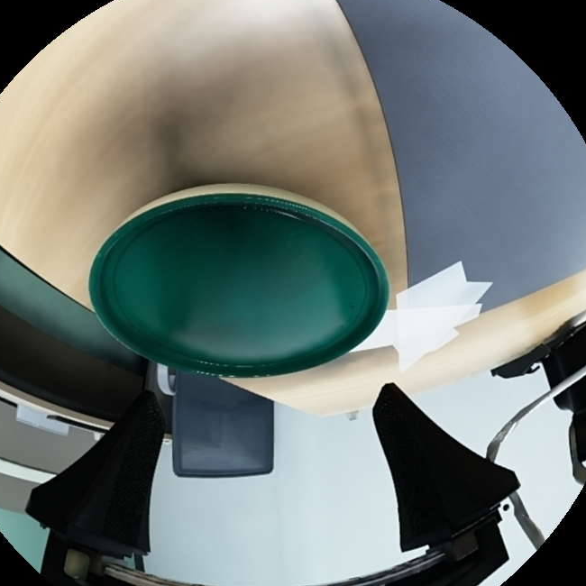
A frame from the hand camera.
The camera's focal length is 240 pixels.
> Which is nearer to the camera, would you say: the surface at <418, 384> or the surface at <404, 512>?
the surface at <404, 512>
> Work out how far the green round disc located at <177, 303> is from the surface at <393, 286>.
2.5 inches
> Compared to the green round disc located at <177, 303>, how much farther from the lens is the surface at <112, 343>?
47.2 inches
